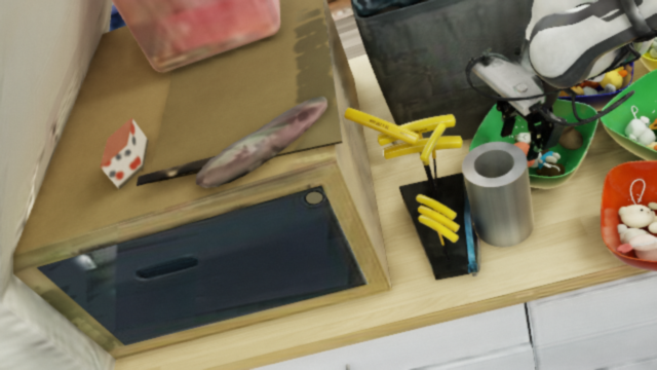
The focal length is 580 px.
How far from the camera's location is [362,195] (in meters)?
0.966

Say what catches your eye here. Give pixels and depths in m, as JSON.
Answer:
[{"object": "metal cylinder", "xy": [500, 223], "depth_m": 0.947}, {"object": "hex key", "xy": [399, 134], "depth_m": 0.939}]

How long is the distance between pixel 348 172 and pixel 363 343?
0.338 metres

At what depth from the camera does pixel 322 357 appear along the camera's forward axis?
3.421ft

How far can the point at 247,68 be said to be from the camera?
3.327ft

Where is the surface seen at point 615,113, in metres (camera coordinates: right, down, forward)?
(0.518, -0.129, 1.041)

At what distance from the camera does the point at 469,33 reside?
3.429 ft

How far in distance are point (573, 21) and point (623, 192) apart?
1.177ft

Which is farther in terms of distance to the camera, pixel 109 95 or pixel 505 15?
pixel 109 95

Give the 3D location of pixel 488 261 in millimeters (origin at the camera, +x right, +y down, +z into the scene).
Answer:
(272, 130, 984)

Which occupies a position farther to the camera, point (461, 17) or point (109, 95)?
point (109, 95)

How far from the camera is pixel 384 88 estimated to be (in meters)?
1.126

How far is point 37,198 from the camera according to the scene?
952 mm

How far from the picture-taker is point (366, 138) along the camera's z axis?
130.3 cm

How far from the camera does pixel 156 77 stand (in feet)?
3.643

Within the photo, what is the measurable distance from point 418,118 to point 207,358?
1.997 ft

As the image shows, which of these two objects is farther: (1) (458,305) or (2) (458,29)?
(2) (458,29)

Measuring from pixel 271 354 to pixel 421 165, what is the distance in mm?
480
